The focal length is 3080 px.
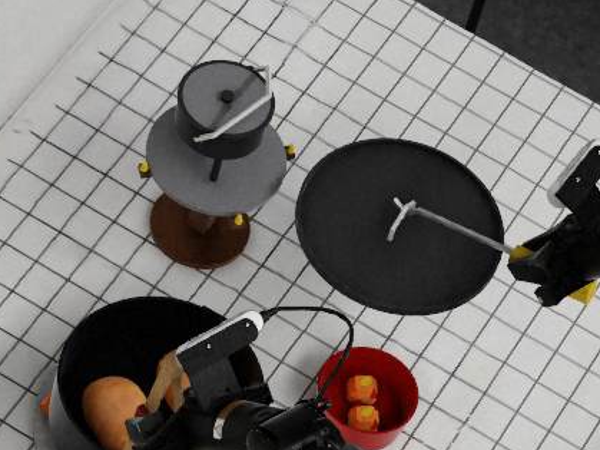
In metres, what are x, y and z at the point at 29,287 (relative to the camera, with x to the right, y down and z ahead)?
(-0.286, 0.066, 3.264)

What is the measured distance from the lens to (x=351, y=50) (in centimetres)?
354.0

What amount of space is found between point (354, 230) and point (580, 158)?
275 mm

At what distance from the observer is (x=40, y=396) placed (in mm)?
3178

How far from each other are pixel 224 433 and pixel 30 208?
644mm

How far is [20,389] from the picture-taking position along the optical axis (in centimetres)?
318.8

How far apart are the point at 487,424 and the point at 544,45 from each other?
143.4 cm

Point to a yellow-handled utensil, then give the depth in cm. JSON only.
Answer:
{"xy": [517, 251], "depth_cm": 312.2}

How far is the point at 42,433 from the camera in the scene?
3.151 metres

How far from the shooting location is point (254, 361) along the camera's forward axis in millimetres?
3150

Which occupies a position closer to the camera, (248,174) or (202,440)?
(202,440)

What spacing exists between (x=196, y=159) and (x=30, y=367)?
0.278 meters

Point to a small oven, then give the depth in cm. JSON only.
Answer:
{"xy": [222, 123], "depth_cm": 316.3}

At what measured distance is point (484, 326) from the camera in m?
3.343

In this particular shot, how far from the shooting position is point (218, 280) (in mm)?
3315

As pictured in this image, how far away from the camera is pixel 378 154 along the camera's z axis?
10.663ft

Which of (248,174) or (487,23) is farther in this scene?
(487,23)

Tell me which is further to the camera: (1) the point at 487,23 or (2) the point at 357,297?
(1) the point at 487,23

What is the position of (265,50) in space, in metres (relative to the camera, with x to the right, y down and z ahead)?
(-0.039, -0.198, 3.515)
